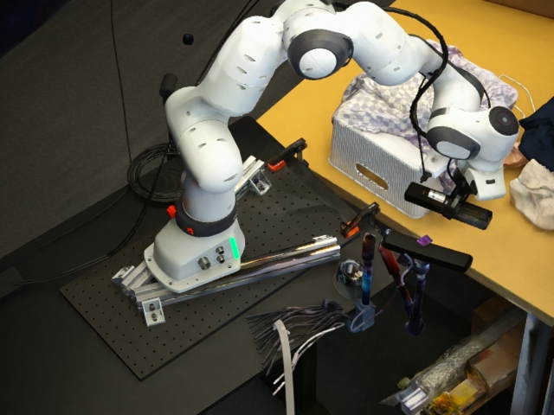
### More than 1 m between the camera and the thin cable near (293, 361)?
yes

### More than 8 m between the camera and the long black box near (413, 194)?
no

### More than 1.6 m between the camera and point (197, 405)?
yes

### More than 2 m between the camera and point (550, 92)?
yes

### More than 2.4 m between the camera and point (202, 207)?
yes

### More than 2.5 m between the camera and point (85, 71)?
yes

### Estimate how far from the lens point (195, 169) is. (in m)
2.81

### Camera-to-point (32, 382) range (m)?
3.00

